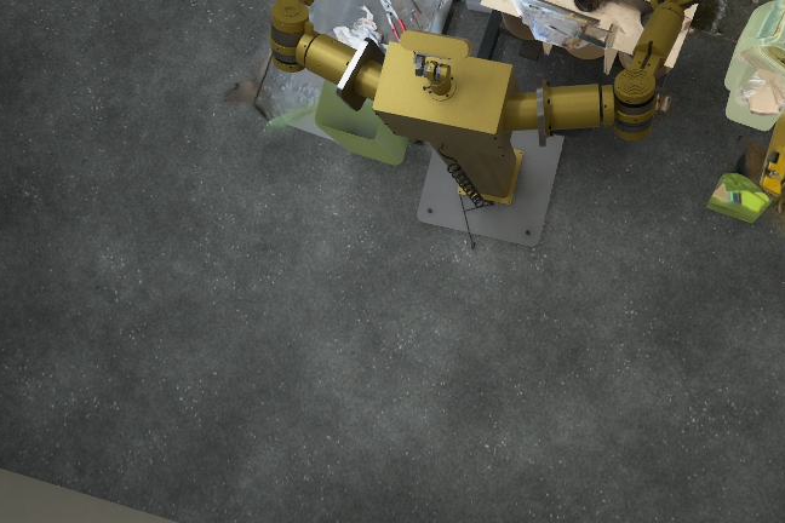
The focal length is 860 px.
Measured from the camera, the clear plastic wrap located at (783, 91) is 2.7 metres away.
